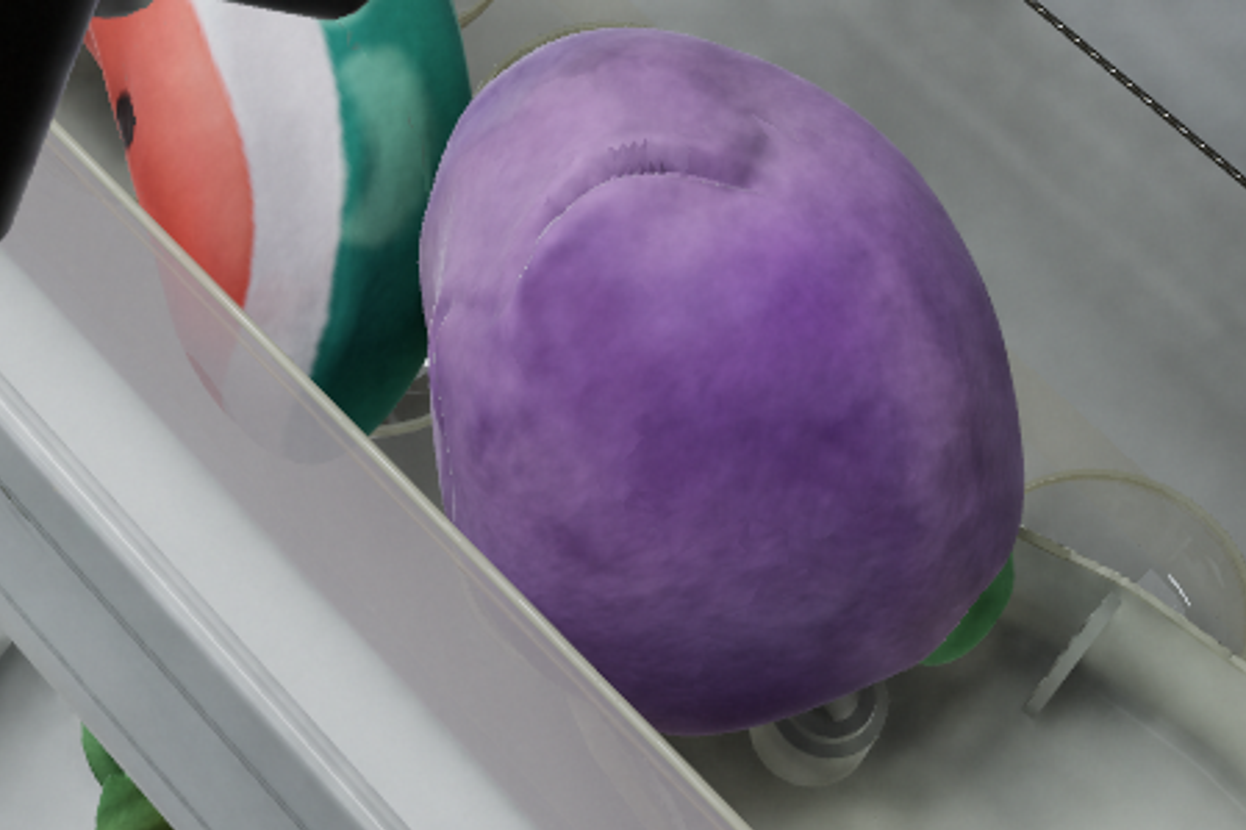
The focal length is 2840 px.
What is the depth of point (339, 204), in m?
0.353
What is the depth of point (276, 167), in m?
0.350
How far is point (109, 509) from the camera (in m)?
0.306
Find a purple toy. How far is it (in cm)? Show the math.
Pixel: (825, 340)
Endpoints: (669, 30), (768, 724)
Apparent span = √((768 - 669)² + (724 - 30)²) = 701 px
True span ≈ 7.9 cm
Distance = focal length × true span / apparent span = 2840 × 7.9 / 701 = 32.0 cm
